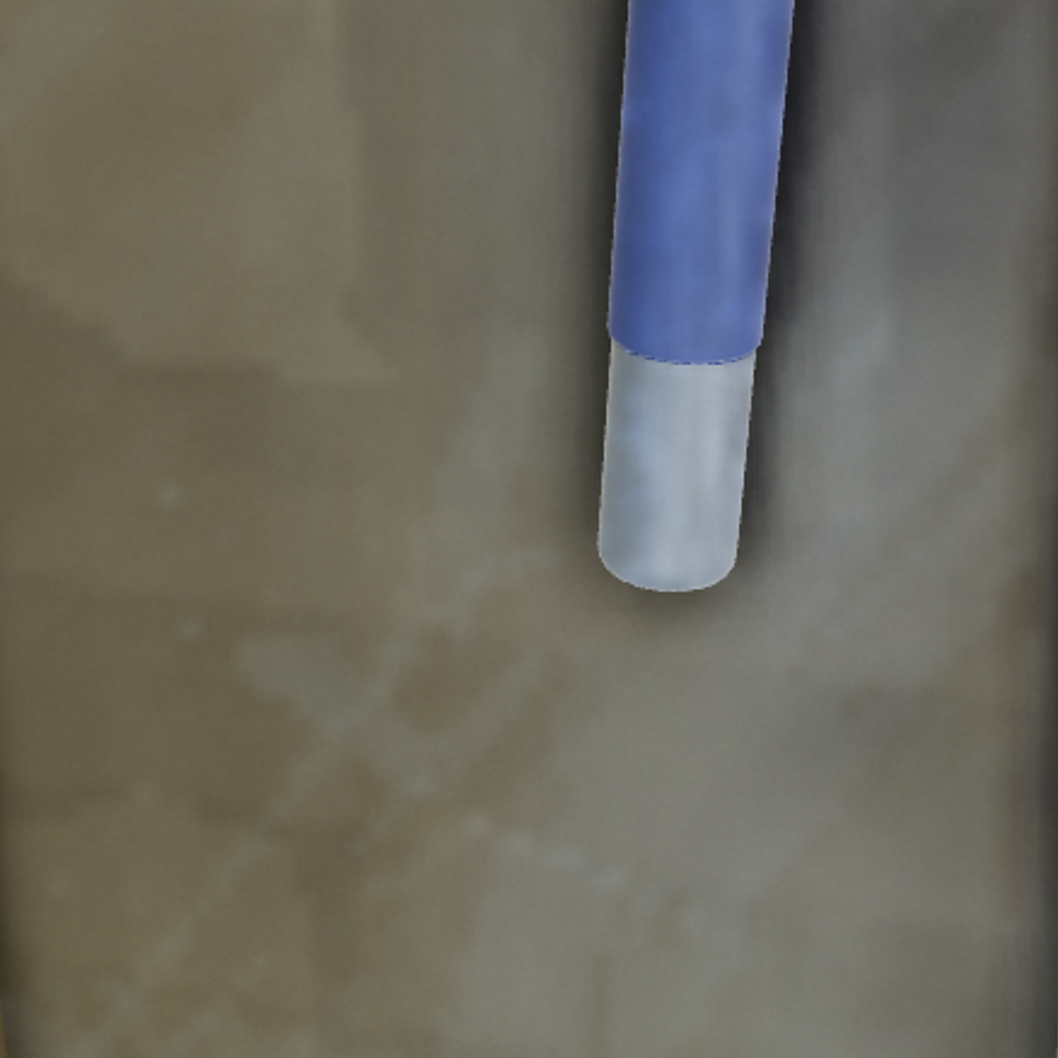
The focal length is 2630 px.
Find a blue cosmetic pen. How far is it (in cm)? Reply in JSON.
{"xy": [694, 49], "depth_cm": 18.3}
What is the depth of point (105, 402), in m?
0.226
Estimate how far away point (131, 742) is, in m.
0.240
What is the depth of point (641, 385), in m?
0.195
